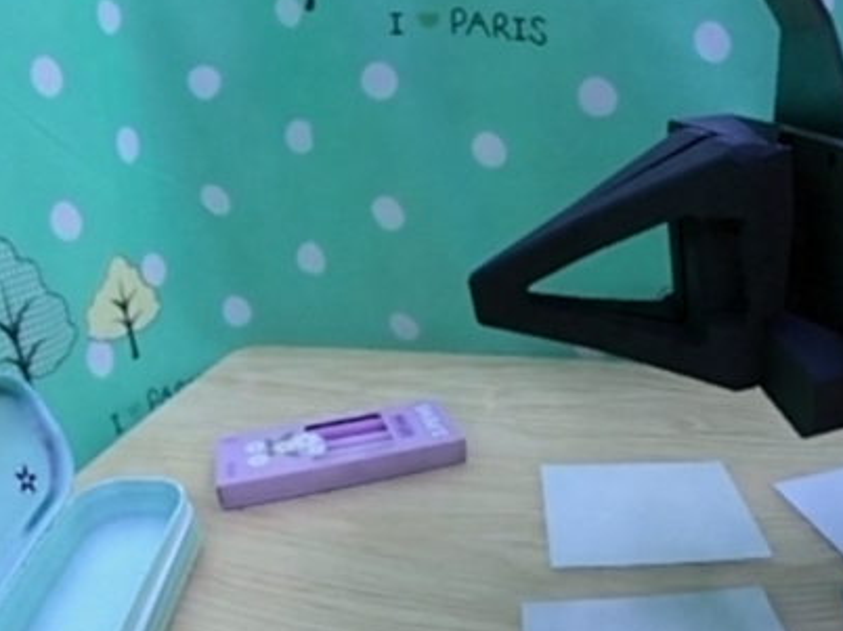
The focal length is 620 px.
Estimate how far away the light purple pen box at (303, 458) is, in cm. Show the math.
True size ≈ 14.1 cm
Edges: (216, 475), (458, 429)
Apparent size = √((458 − 216)² + (475 − 429)²) = 246 px
Depth = focal length × true size ÷ apparent size = 620 × 14.1 ÷ 246 = 35.5 cm
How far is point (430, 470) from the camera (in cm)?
35.1
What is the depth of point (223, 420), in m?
0.405
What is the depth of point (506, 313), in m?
0.163
